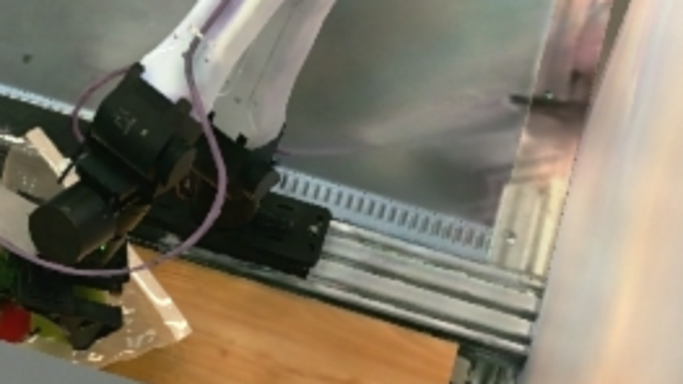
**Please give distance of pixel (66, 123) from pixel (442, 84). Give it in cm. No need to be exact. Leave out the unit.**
39

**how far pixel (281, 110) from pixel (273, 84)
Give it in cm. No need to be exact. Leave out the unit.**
5

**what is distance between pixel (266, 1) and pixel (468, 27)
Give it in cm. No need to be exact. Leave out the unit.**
56

